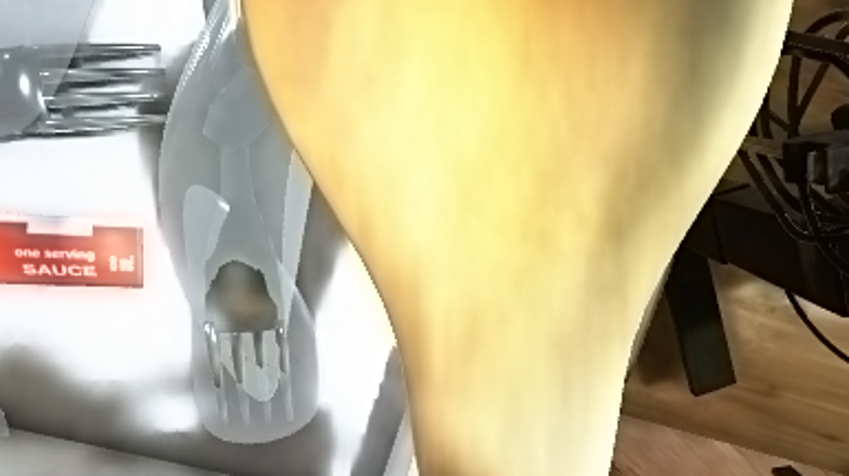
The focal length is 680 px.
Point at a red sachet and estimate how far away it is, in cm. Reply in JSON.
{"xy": [62, 252], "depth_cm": 23.0}
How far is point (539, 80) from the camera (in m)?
0.091
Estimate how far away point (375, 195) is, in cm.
8.6
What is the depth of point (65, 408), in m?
0.246
